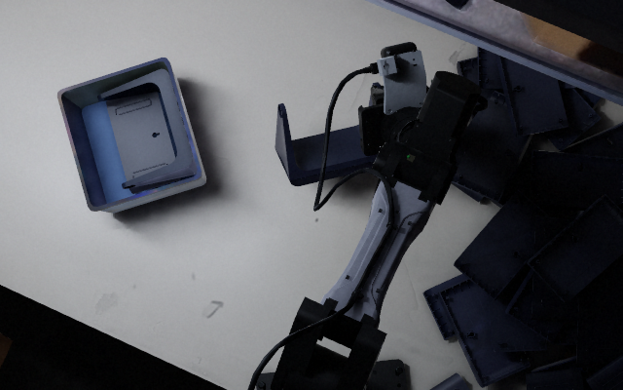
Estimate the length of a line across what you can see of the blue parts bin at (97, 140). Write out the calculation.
Real span: about 17.8 cm
Edge pixels: (112, 73), (149, 201)
Apparent span = sqrt((149 - 112)^2 + (201 - 73)^2) = 133 px
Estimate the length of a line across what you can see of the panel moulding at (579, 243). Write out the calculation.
Real span: about 7.3 cm
Edge pixels: (565, 227), (604, 270)
Apparent span = sqrt((604 - 565)^2 + (270 - 227)^2) = 58 px
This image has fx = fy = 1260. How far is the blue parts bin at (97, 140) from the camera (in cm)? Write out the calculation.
Depth = focal length * real span / apparent span = 1260 * 17.8 / 133 = 168.6 cm
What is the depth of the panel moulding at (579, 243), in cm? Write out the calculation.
Depth = focal length * real span / apparent span = 1260 * 7.3 / 58 = 158.6 cm
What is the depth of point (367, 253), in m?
1.306
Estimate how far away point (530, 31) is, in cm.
127.7
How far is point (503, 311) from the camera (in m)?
1.648
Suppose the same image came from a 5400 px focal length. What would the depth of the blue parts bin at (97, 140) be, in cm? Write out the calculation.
Depth = focal length * real span / apparent span = 5400 * 17.8 / 133 = 722.7 cm
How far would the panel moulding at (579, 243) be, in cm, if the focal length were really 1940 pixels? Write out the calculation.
Depth = focal length * real span / apparent span = 1940 * 7.3 / 58 = 244.2 cm
